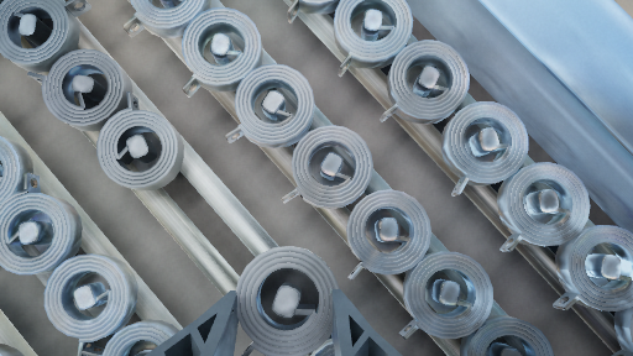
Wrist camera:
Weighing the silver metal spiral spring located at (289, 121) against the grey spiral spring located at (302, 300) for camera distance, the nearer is the grey spiral spring.
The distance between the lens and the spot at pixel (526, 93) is 15.3 centimeters.
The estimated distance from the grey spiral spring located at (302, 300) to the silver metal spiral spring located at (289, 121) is 5.0 centimeters.
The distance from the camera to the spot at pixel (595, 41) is 13.7 centimeters.
